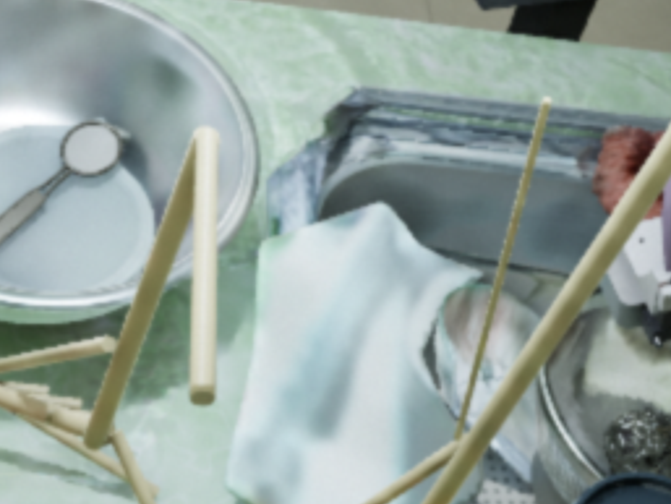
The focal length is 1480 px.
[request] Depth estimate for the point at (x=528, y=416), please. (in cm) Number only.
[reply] 95.1
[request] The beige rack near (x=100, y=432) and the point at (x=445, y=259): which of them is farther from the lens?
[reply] point at (x=445, y=259)
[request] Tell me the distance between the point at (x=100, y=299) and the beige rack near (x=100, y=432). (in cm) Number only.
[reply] 14.7
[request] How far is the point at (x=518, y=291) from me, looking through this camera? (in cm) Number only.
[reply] 96.2
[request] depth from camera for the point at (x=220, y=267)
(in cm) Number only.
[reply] 91.5
